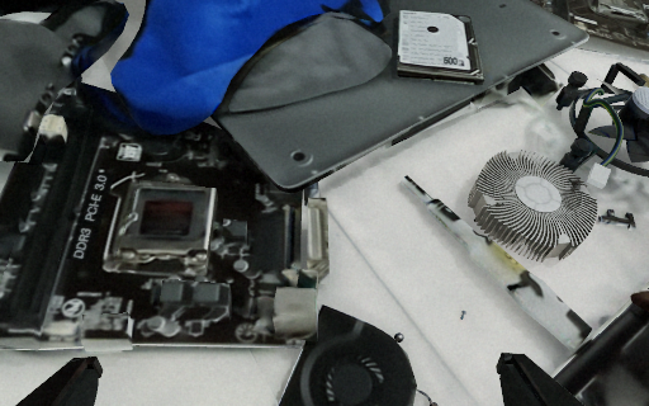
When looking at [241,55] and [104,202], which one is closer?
[104,202]

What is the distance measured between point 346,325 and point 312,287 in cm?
3.1

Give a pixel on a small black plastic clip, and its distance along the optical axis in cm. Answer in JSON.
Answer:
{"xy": [610, 217], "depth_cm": 37.2}

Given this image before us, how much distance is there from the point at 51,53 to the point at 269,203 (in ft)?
0.623

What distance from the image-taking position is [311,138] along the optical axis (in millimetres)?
345

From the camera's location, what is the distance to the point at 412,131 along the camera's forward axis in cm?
40.1

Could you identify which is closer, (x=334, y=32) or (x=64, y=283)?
(x=64, y=283)

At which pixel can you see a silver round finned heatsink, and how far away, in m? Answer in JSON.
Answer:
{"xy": [559, 194], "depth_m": 0.358}

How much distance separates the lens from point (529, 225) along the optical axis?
0.346 m

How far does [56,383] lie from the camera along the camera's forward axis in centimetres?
9.3

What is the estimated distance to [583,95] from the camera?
0.419 metres

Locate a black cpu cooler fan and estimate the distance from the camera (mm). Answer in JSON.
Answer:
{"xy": [634, 128], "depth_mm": 367}

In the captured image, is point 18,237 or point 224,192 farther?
point 224,192

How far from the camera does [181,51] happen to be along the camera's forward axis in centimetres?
37.4

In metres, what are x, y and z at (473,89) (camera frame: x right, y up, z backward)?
(0.116, 0.088, -0.390)

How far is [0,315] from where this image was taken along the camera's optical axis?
254mm

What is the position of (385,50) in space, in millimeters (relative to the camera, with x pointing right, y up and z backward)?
(50, 124, -407)

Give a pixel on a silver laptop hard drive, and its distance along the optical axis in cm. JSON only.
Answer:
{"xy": [418, 50], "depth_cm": 40.7}

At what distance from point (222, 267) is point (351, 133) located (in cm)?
12.8

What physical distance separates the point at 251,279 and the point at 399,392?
10.6cm

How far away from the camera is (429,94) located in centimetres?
38.3
